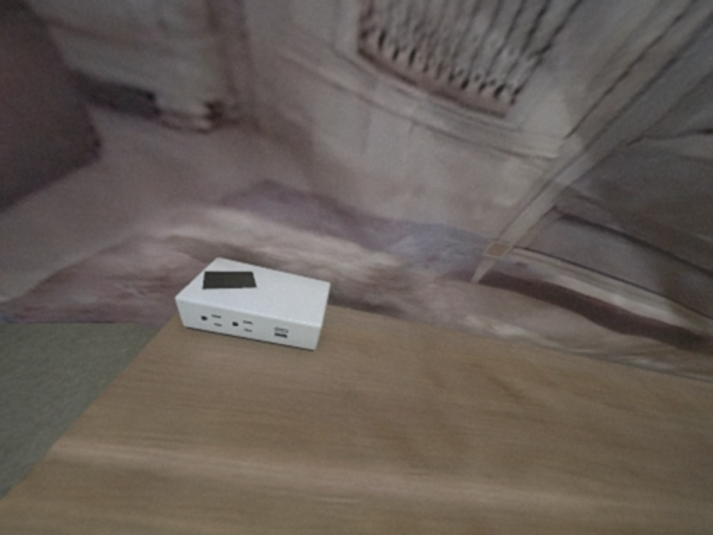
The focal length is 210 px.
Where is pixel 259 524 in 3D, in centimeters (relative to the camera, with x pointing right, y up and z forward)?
(-6.4, -16.9, 13.8)

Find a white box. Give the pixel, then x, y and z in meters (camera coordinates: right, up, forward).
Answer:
(219, 294), at (-0.136, -0.027, 0.209)

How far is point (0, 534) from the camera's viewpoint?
11.4cm

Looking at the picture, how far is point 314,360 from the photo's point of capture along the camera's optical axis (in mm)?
232

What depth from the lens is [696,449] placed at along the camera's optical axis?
0.898 ft

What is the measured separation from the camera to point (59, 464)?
13.6 centimetres

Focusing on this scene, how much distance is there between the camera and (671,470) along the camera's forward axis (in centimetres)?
24.3

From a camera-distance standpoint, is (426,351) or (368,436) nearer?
(368,436)

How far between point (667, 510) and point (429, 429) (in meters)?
0.249

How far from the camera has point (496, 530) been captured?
166mm

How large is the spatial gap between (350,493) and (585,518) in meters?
0.215

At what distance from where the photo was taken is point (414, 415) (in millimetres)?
215

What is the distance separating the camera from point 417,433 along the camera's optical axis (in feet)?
0.666

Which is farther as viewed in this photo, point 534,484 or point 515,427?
point 515,427

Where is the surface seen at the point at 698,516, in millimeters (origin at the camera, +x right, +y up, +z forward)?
(344, -250, 212)

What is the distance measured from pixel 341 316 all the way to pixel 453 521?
0.668 ft

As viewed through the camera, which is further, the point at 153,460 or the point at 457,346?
the point at 457,346

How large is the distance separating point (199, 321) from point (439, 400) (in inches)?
10.54
